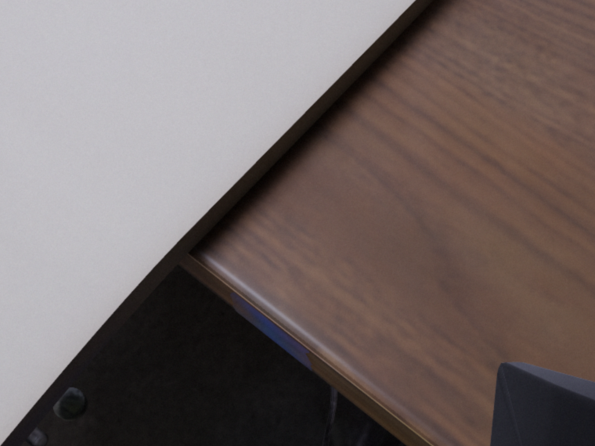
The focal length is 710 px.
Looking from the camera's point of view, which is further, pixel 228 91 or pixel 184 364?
pixel 184 364

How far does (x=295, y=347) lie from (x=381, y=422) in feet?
0.117

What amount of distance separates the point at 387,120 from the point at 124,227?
0.095m

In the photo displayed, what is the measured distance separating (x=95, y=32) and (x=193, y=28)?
1.31 inches

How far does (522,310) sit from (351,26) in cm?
10.9

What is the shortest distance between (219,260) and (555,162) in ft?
0.376

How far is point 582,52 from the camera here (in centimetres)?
25.5

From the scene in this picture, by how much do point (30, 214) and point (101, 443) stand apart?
0.904 metres

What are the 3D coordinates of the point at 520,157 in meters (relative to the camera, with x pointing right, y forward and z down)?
(0.074, 0.237, -0.022)

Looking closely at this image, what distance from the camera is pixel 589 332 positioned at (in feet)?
0.695

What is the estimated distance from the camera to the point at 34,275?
209 mm

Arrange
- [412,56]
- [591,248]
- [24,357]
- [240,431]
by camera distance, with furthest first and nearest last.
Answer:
[240,431] → [412,56] → [591,248] → [24,357]

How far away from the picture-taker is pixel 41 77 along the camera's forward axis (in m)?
0.234

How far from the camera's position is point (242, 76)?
23.4 centimetres

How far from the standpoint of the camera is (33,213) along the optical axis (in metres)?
0.215

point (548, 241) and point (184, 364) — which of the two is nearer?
point (548, 241)

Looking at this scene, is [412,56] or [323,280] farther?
[412,56]

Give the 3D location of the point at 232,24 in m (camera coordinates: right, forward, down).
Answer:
(-0.022, 0.243, -0.067)

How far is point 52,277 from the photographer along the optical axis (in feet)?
0.683

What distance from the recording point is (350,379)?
207mm

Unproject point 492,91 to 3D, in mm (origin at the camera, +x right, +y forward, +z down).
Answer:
(67, 248, -46)

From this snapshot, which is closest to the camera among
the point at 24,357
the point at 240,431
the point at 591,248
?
the point at 24,357

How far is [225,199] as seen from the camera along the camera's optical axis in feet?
0.718
